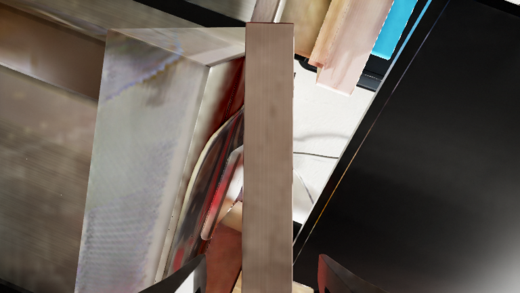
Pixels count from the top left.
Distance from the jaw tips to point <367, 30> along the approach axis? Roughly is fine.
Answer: Depth-wise, along the approach, point <367, 30> lies in front of the fingers by 8 cm.
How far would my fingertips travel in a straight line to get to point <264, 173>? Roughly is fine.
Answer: Distance from the claw tips to point <264, 173> is estimated at 4 cm.
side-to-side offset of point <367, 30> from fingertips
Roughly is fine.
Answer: The side-to-side move that centers the gripper on point <367, 30> is 6 cm right.
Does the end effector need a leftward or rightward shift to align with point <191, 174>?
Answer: To bring the tool in line with point <191, 174>, nudge it left.
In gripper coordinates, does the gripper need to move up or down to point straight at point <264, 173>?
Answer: To aim directly at point <264, 173>, the end effector must shift, in its own frame, up.
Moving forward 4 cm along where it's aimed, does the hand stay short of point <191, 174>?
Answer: no
